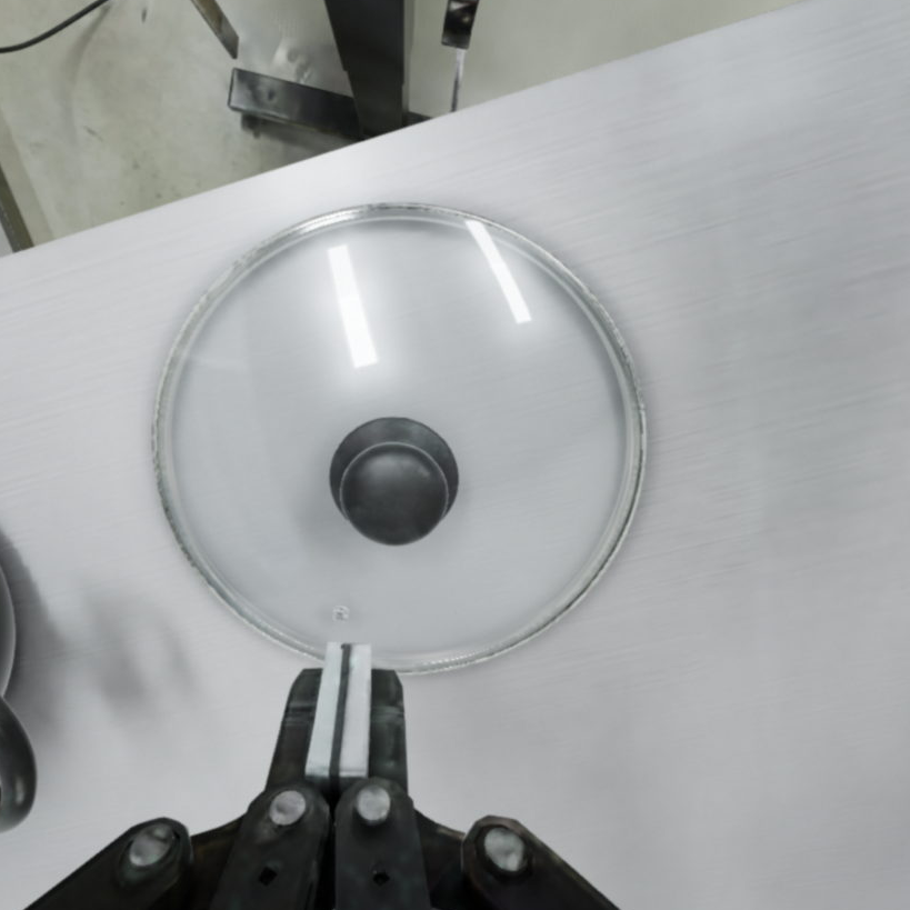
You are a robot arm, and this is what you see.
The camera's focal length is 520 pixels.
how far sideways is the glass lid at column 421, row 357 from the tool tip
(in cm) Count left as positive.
-2.4
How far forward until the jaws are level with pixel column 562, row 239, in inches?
5.9
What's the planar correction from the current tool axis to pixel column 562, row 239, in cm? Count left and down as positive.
-9.1, -11.4
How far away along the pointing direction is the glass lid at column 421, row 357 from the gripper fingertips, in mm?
124
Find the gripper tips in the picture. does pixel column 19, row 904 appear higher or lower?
lower
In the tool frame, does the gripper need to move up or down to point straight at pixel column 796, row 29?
up
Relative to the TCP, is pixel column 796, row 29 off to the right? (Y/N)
Y
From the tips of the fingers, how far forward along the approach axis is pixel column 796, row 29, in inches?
5.7
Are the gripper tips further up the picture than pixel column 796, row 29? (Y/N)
N
